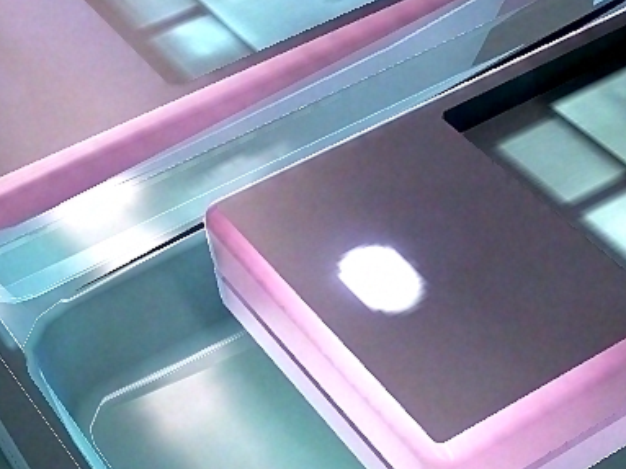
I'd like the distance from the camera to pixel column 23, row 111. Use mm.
202 millimeters.
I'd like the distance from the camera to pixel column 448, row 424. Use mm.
151 millimeters.
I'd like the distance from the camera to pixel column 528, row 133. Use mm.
193 millimeters.
